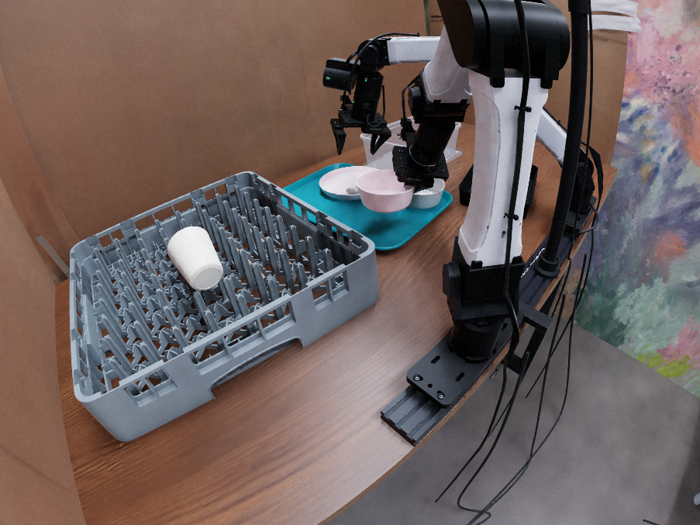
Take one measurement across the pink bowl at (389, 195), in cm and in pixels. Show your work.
Actual span ≈ 10.7 cm
Edge pixels: (358, 191), (413, 191)
Apparent span = 413 − 358 = 55 px
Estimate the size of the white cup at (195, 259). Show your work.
Actual span ≈ 10.5 cm
Edge pixels: (180, 229), (210, 288)
Apparent span = √((210 − 180)² + (288 − 229)²) = 66 px
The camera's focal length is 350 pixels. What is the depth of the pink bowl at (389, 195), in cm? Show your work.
Distance = focal length × actual span ÷ apparent span = 350 × 10.7 ÷ 55 = 68.1 cm
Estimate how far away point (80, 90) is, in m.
0.633
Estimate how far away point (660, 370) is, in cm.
88.4
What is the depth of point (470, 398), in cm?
110.5
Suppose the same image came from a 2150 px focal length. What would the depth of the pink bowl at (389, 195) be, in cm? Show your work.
Distance = focal length × actual span ÷ apparent span = 2150 × 10.7 ÷ 55 = 418.3 cm
